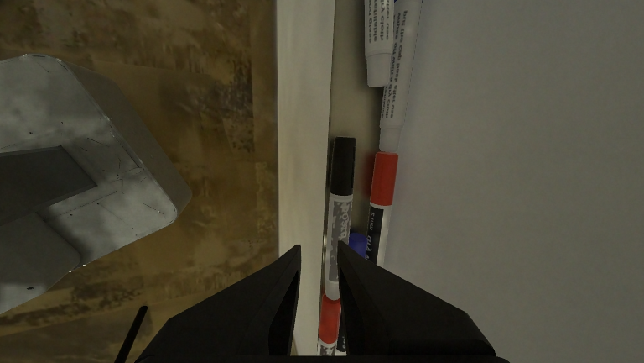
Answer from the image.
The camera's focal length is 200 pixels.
From where this photo was taken, how far away is the blue-capped marker located at (x=402, y=17) in centimetres? Return JSON.
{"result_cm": 12.5}
Tell me the distance between the camera and the surface at (x=531, y=283). Report lengths in centimetres. Return JSON.
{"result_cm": 8.6}
Compare the red cylinder located at (x=329, y=325) with the surface at (x=18, y=147): which one is closer to the camera? Return JSON.
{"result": "red cylinder located at (x=329, y=325)"}
distance from camera to the surface at (x=638, y=207) in centimetres? Return JSON.
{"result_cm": 6.1}
